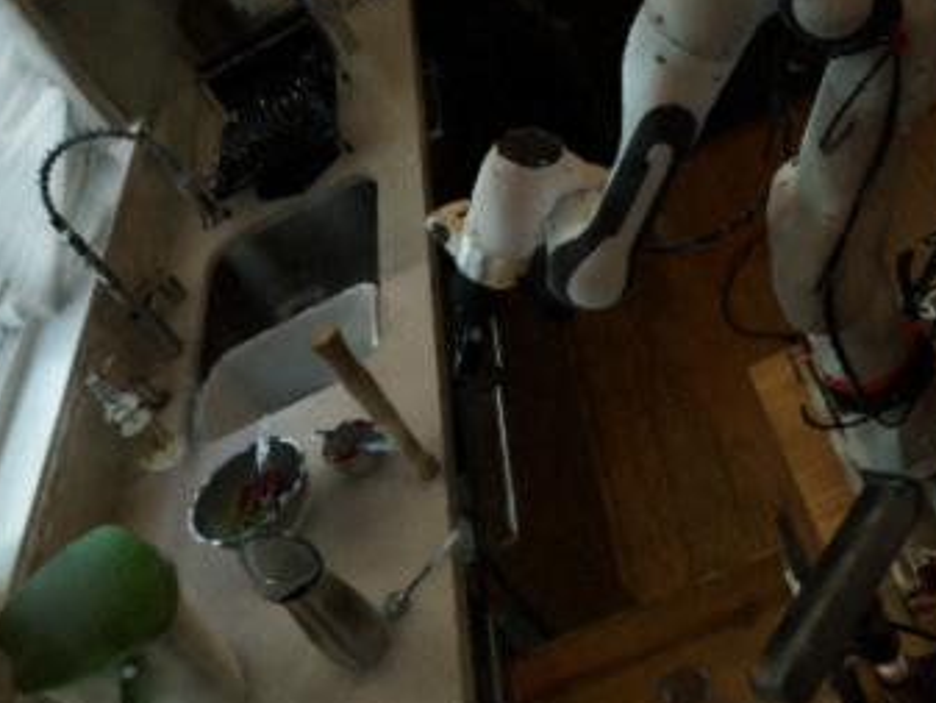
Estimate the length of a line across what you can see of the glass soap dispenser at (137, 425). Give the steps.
True size ≈ 19.8 cm
Opposite edges: (96, 372), (169, 466)
Apparent size = sqrt((169 - 96)^2 + (466 - 372)^2) = 119 px
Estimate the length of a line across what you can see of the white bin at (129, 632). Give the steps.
True size ≈ 18.6 cm
Opposite edges: (60, 702), (191, 604)
Apparent size = sqrt((191 - 60)^2 + (702 - 604)^2) = 164 px
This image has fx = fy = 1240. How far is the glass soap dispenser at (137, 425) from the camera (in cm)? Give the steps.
Distance = focal length * true size / apparent size = 1240 * 19.8 / 119 = 206.3 cm
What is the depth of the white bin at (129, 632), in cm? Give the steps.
Distance = focal length * true size / apparent size = 1240 * 18.6 / 164 = 140.6 cm
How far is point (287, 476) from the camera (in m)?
1.874
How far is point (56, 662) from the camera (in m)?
1.442
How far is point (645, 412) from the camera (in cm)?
305.9
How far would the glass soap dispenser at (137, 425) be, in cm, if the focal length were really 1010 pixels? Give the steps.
Distance = focal length * true size / apparent size = 1010 * 19.8 / 119 = 168.1 cm
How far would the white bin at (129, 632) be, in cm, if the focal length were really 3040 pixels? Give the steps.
Distance = focal length * true size / apparent size = 3040 * 18.6 / 164 = 344.8 cm
